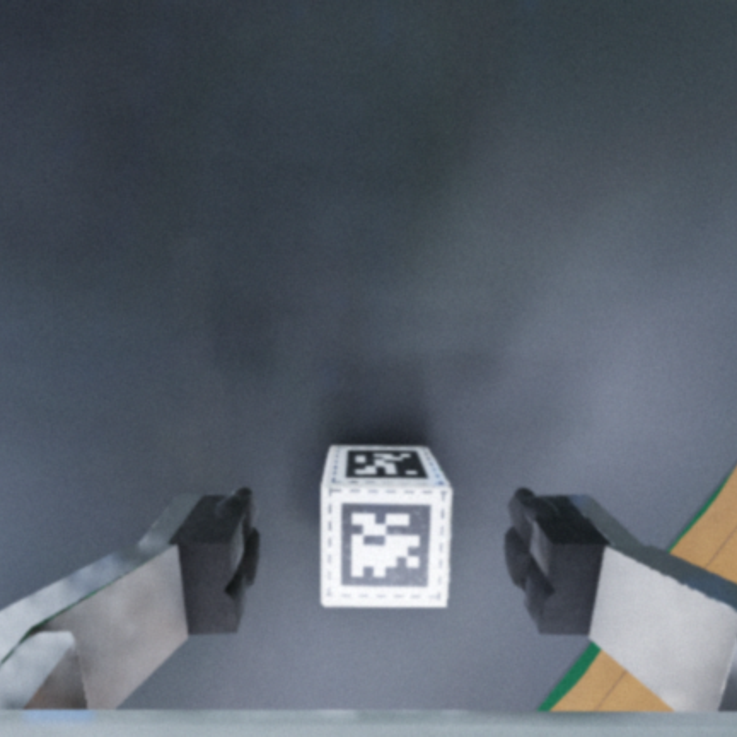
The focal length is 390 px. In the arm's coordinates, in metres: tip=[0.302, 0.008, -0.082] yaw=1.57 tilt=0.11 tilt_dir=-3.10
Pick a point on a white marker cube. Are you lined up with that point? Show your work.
White marker cube: at (384, 517)
Where the gripper would land: (380, 509)
Error right in the picture ~ 0.001 m
Error up in the picture ~ -0.002 m
Picture right, in the arm's axes = (cos(yaw), sin(yaw)) = (cos(1.57), sin(1.57)) = (0.001, 1.000)
Picture up, in the arm's axes = (-sin(yaw), cos(yaw)) = (-1.000, 0.001)
Move = error right * picture right + error up * picture up = 0.001 * (0.001, 1.000) + (-0.002) * (-1.000, 0.001) = (0.002, 0.001) m
Target = tip + move = (0.302, 0.008) + (0.002, 0.001) = (0.304, 0.009) m
Distance to move = sqrt(0.002**2 + 0.001**2) = 0.002 m
Lined up (within 0.02 m)? 0.002 < 0.02, so yes
